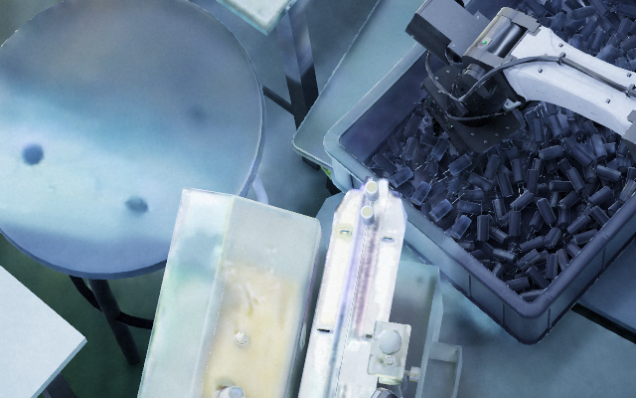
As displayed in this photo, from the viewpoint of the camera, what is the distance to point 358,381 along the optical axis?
2.346 metres

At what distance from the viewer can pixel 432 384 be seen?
261.9 centimetres

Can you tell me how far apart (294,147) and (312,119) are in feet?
0.128

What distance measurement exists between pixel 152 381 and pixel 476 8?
0.634 metres

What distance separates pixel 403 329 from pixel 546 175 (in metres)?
0.485

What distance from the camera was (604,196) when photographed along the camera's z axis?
2673mm

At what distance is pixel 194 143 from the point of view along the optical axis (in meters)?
2.676

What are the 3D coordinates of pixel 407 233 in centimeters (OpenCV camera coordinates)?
(9.9, 3.8, 264.1)

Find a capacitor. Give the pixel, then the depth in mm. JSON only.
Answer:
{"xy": [584, 157], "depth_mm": 2688}

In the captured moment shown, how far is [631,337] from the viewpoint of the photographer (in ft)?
8.787

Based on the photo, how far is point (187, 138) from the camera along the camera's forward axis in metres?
2.679

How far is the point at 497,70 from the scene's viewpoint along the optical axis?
238.6 centimetres

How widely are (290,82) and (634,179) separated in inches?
19.79

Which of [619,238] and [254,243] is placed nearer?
[254,243]

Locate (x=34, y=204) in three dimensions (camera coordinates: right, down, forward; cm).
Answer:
(-31.6, 0.6, 267.2)

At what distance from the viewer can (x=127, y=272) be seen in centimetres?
264.0

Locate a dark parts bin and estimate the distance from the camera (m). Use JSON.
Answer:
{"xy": [601, 256], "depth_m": 2.600}

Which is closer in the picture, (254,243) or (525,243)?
(254,243)

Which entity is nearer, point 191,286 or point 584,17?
point 191,286
